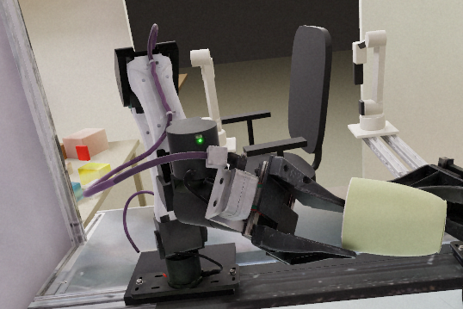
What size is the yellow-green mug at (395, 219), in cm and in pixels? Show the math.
True span ~ 10.3 cm
Edges: (343, 212), (444, 227)
Span in pixels = sqrt((444 - 343)**2 + (227 - 212)**2) = 102 px
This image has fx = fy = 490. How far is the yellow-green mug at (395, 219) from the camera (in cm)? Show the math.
Distance from the camera = focal length * true span / span in pixels = 490 * 10.3 / 102 = 49.5 cm
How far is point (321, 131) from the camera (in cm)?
213.9
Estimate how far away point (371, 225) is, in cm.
50.6
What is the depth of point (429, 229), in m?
0.497
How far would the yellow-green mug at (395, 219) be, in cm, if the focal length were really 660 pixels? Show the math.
Distance from the camera = focal length * true span / span in pixels = 660 * 10.3 / 102 = 66.6 cm
